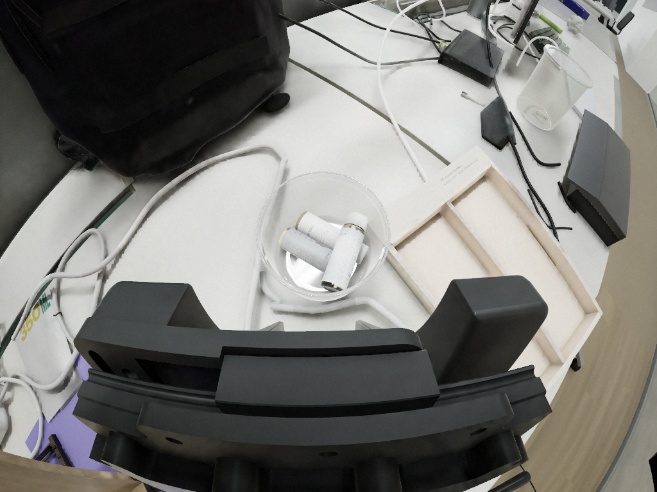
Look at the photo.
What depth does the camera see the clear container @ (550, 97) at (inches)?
13.4

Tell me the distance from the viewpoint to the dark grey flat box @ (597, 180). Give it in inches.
12.2

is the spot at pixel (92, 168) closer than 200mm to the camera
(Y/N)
N

